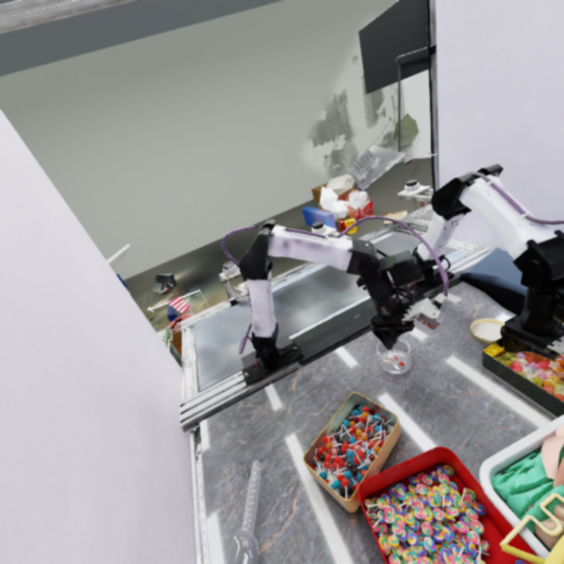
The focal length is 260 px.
Of the green cloth near <523, 490> and the clear plastic scoop near <249, 552>, the one with the larger depth is the clear plastic scoop.
Comparing the rainbow swirl candies near <426, 494> and the spot at <366, 84>, the more distant object is the spot at <366, 84>.
The depth of the spot at <462, 458> is 49.1 centimeters.
The photo places the spot at <460, 525> at a depth of 41.0 centimeters.
The clear plastic scoop near <249, 552> lies at a distance from the green cloth near <523, 490> of about 42.4 centimeters.
The photo places the spot at <233, 320> at a depth of 112.3 centimeters.
Between the spot at <233, 320> and the rainbow swirl candies near <426, 494>, the distance is 83.8 centimeters.
